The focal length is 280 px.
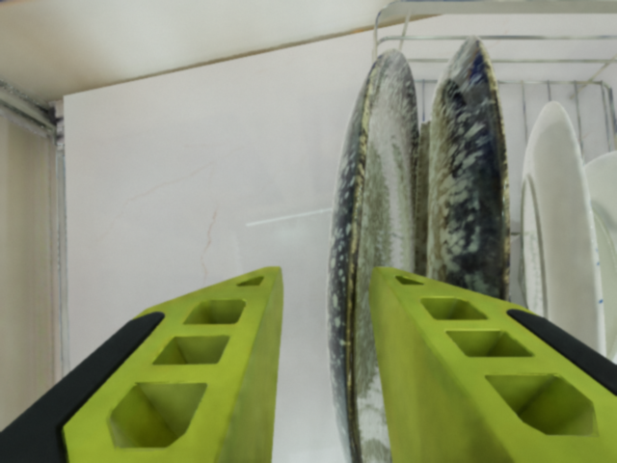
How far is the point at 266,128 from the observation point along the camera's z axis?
1.279 ft

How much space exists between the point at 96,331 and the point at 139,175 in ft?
0.697

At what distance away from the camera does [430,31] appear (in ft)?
1.307

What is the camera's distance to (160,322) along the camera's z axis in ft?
0.178

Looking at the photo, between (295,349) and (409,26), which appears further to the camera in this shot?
(409,26)

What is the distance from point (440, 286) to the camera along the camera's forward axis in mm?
68

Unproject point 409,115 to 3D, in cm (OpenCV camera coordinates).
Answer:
(8.4, -9.7, 23.3)

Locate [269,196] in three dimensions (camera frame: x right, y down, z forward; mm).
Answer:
(-52, -47, 373)

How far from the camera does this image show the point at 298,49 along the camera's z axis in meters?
0.408

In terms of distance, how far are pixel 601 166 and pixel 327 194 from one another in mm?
251

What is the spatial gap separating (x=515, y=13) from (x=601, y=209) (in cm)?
21.8

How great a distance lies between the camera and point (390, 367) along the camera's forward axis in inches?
2.70

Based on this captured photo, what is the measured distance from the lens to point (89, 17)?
1.073 feet

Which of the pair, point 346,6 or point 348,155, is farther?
point 346,6

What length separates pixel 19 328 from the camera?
362 mm

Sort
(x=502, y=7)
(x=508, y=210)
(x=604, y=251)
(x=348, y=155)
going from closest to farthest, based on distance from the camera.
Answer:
(x=508, y=210)
(x=348, y=155)
(x=604, y=251)
(x=502, y=7)

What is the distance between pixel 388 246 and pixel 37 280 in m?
0.487

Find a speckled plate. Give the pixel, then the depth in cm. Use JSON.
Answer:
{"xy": [447, 184], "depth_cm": 9.4}
